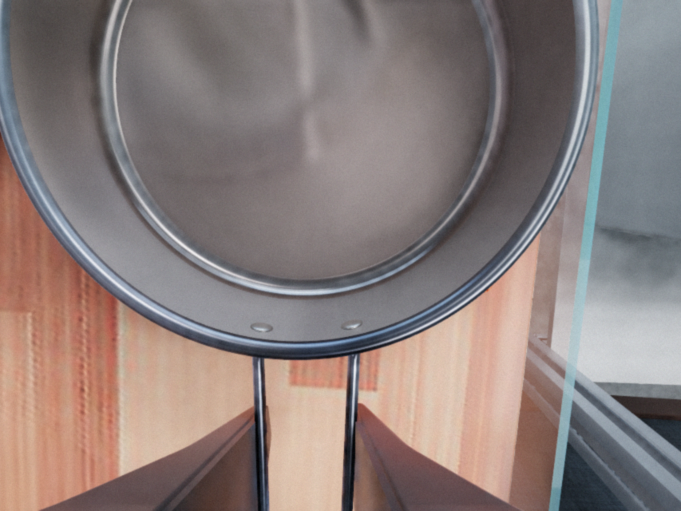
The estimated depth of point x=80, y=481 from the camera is 17.4 cm.
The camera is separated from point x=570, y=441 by 41.7 cm.
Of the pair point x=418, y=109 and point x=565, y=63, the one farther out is point x=418, y=109.
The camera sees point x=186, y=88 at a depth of 10.5 cm.
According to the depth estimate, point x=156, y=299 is 8.7 cm from the camera.
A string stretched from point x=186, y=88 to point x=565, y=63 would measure 7.6 cm.
